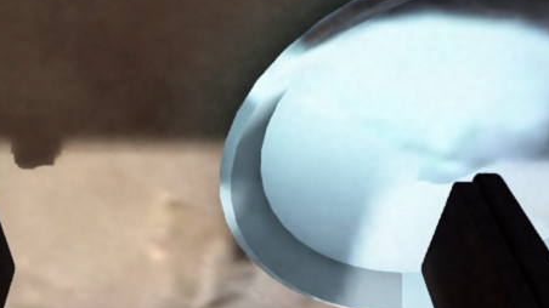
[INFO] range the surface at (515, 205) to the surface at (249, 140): 4.2 cm
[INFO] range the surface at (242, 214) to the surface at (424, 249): 4.5 cm
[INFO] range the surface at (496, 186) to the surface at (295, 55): 3.5 cm
